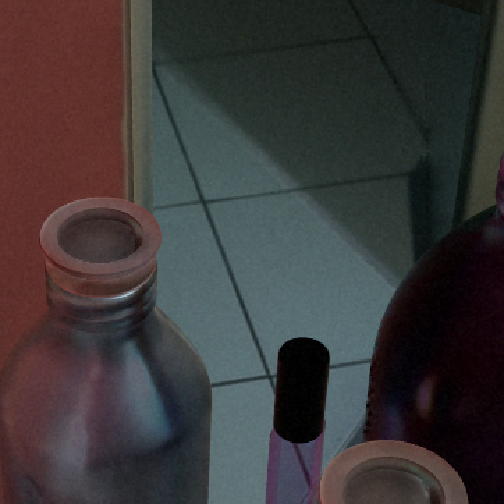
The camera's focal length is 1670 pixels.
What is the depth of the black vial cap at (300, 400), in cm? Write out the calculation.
Real size ≈ 3.9 cm
Edge pixels: (297, 442), (305, 337)
Size in pixels = √((305 − 297)² + (442 − 337)²) = 105 px
Depth = focal length × real size ÷ size in pixels = 1670 × 3.9 ÷ 105 = 62.0 cm
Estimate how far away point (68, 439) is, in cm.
49.1
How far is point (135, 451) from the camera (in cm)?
49.2
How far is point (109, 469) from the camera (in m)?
0.493
